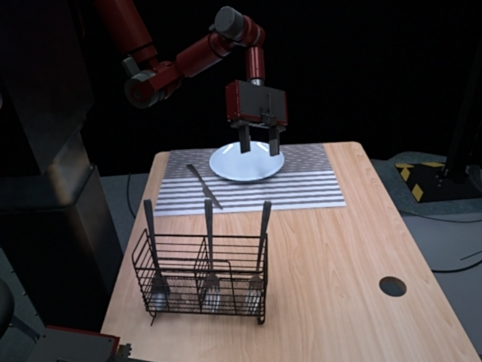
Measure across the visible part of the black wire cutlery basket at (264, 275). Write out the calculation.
Actual size ≈ 20.5 cm
Edge pixels: (136, 277), (268, 275)
Size in pixels = sqrt((268 - 136)^2 + (277 - 275)^2) = 132 px
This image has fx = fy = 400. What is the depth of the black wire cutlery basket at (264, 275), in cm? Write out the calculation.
Distance = focal length * actual size / size in pixels = 400 * 20.5 / 132 = 62.1 cm
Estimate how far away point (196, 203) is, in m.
0.942
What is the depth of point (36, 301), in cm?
83.3
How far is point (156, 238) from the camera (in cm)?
84.9
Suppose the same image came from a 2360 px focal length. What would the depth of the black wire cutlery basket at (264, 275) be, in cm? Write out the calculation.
Distance = focal length * actual size / size in pixels = 2360 * 20.5 / 132 = 366.5 cm
